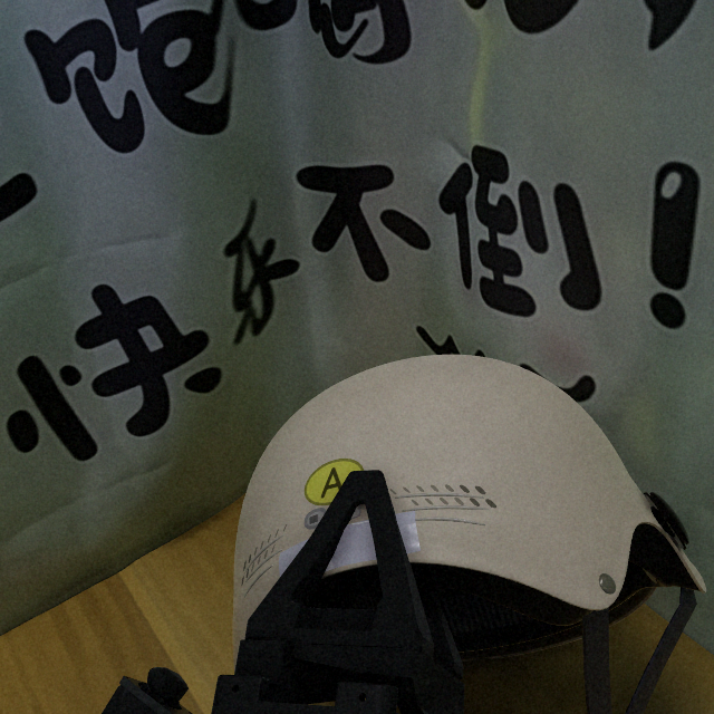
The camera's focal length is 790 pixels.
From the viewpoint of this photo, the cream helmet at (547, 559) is 30.4 cm away.
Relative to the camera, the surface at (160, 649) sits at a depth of 57.2 cm.
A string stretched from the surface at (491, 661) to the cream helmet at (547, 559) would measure 24.2 cm.
